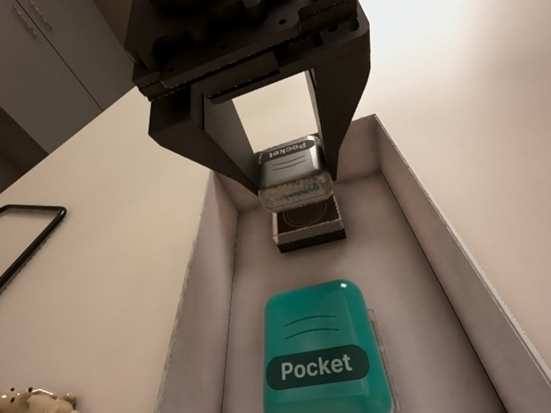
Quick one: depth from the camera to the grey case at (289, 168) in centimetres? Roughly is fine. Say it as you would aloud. sixteen centimetres
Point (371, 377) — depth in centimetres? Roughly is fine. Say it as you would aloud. nine centimetres
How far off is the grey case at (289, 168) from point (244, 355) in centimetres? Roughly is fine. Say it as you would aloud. ten centimetres
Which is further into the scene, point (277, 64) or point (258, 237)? point (258, 237)
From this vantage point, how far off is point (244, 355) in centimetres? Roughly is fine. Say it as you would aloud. fifteen centimetres
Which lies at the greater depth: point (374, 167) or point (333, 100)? point (374, 167)
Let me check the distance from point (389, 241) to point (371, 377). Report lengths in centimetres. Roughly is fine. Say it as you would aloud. nine centimetres
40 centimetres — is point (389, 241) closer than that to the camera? yes
